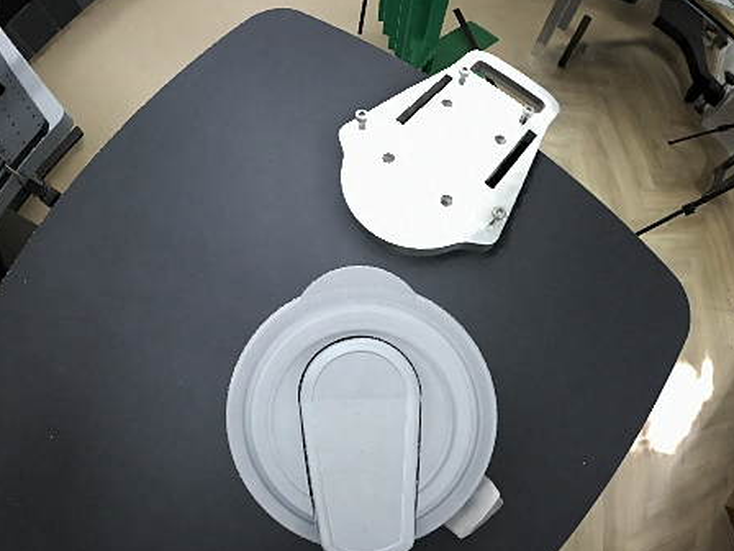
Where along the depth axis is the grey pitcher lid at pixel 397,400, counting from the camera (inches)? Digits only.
4.4
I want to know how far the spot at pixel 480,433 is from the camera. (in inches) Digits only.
4.5
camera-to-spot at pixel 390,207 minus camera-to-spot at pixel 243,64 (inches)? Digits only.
-3.1
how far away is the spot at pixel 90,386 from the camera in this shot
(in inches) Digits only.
13.3
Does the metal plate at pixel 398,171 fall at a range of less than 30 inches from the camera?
Yes
